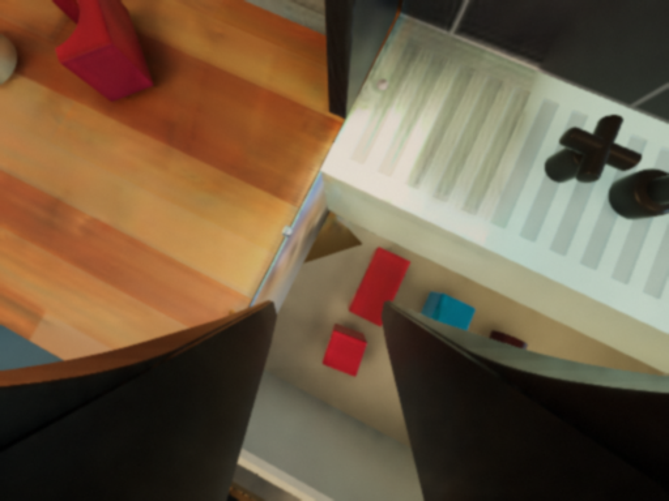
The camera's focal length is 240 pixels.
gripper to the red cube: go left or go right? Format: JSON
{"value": "right"}

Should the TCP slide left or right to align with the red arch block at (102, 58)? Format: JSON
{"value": "left"}

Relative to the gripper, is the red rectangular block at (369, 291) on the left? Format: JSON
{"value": false}

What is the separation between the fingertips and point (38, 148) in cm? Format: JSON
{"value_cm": 21.0}

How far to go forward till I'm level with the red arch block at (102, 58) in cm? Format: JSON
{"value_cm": 9.7}

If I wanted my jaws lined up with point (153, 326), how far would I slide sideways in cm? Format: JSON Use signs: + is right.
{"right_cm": -10.2}

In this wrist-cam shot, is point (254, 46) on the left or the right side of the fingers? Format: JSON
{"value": "left"}

